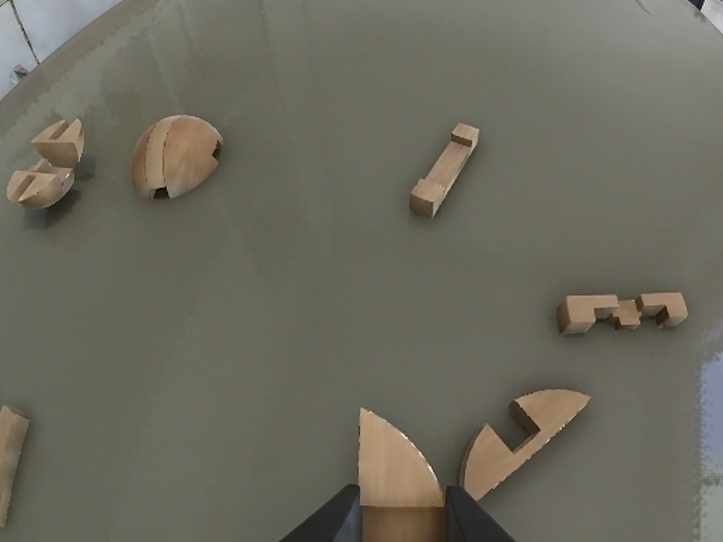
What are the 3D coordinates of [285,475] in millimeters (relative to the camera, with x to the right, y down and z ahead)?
(-27, 68, 118)

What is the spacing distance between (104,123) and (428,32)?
0.257 m

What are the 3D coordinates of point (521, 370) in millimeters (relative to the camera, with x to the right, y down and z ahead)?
(56, 36, 129)

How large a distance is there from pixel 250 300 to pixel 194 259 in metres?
0.036

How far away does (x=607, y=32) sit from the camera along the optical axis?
0.268m

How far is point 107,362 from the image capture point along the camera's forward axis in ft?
0.466

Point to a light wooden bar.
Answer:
[13,416]

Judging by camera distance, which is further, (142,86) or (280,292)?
(142,86)

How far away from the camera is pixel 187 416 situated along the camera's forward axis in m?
0.130

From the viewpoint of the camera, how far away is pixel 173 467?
12.0cm

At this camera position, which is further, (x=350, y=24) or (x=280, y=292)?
(x=350, y=24)

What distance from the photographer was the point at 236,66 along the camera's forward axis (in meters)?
0.254

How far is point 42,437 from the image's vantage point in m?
0.124

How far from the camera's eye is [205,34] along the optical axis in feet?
0.974

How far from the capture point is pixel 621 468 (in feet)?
0.341

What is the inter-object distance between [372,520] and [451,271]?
10.2 cm

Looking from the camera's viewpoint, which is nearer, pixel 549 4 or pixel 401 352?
pixel 401 352

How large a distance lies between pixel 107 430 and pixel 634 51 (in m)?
0.445
